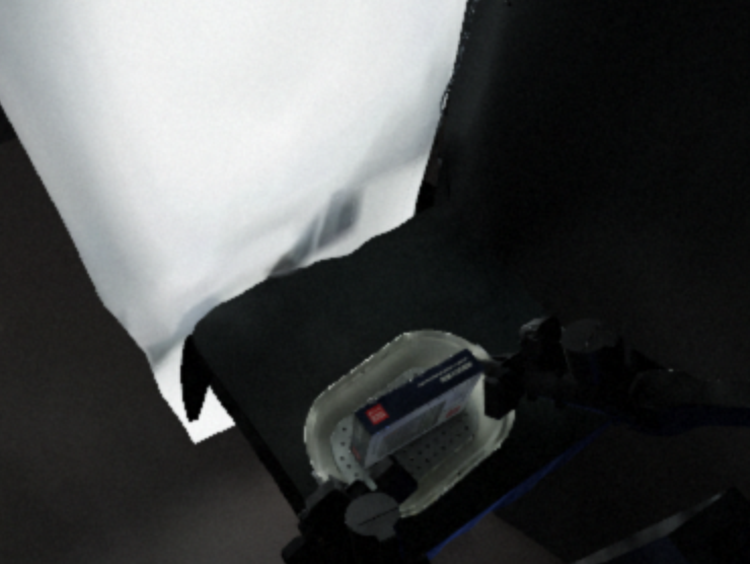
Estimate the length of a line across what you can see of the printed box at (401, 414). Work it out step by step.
Real size ≈ 21.1 cm
Edges: (348, 446), (482, 366)
Size in the image = √((482 − 348)² + (446 − 366)²) = 156 px
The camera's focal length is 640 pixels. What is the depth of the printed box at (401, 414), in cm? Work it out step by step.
Depth = focal length × real size ÷ size in the image = 640 × 21.1 ÷ 156 = 86.6 cm
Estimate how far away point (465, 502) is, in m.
0.929
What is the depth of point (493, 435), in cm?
92.0
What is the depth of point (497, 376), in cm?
83.4
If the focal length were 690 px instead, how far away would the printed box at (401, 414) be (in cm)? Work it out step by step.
Depth = focal length × real size ÷ size in the image = 690 × 21.1 ÷ 156 = 93.3 cm
